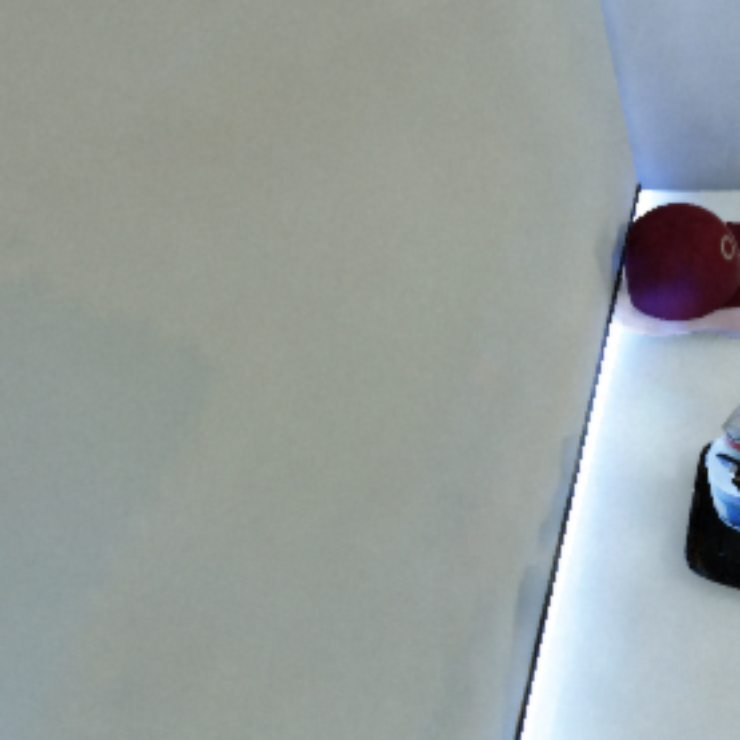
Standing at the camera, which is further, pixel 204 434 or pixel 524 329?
pixel 524 329

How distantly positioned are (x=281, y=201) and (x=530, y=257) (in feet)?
1.659

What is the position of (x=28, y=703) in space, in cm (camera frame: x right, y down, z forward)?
(-17.4, 16.7, 38.4)

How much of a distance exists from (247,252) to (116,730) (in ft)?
0.975

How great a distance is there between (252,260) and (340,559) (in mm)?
280

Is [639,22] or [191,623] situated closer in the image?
[191,623]

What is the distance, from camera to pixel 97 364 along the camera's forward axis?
38.3 centimetres

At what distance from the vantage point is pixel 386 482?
0.656 metres

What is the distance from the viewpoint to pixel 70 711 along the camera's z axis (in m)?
0.407

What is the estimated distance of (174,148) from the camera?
15.79 inches

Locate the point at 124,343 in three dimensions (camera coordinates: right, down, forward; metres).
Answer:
(-0.138, -0.019, 0.395)

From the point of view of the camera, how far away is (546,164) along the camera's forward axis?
3.024 feet

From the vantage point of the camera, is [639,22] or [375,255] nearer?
[375,255]

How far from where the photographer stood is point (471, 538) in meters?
0.832

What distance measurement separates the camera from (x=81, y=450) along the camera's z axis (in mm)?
384

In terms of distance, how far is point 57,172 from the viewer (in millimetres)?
344

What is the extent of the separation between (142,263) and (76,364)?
0.068 meters
